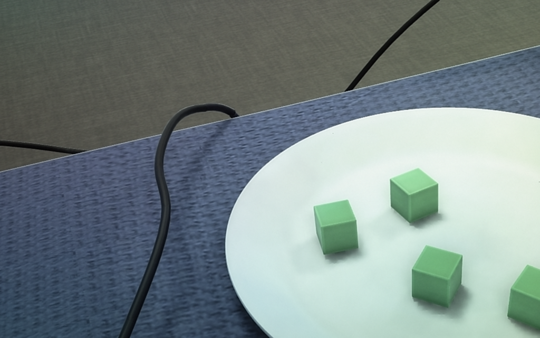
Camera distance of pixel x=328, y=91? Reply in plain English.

Pixel x=328, y=91 sits 6.8 feet from the camera.

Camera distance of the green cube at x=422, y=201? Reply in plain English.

The green cube at x=422, y=201 sits 1.7 feet from the camera.

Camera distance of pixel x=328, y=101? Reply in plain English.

Pixel x=328, y=101 sits 2.1 feet from the camera.

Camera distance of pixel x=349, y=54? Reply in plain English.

Pixel x=349, y=54 sits 7.3 feet from the camera.

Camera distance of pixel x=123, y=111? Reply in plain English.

Pixel x=123, y=111 sits 6.8 feet from the camera.

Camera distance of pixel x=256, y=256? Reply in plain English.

Pixel x=256, y=256 sits 1.6 feet from the camera.

